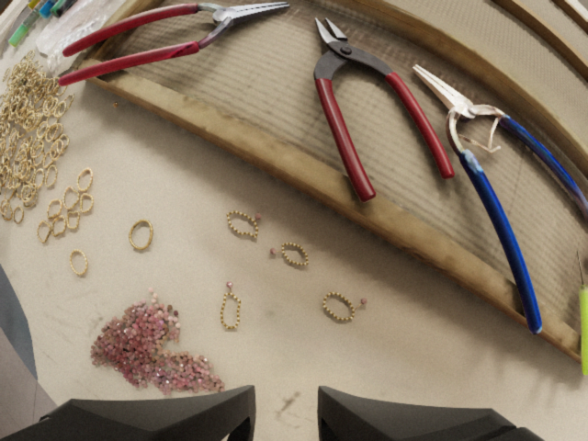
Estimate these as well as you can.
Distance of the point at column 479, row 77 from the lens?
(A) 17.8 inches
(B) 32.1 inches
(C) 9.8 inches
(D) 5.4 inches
D

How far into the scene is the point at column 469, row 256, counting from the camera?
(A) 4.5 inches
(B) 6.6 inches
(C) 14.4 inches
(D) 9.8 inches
A

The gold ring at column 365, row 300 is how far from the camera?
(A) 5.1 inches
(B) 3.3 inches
A

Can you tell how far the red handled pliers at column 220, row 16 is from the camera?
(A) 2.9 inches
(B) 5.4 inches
B

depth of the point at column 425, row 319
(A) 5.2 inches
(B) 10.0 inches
A

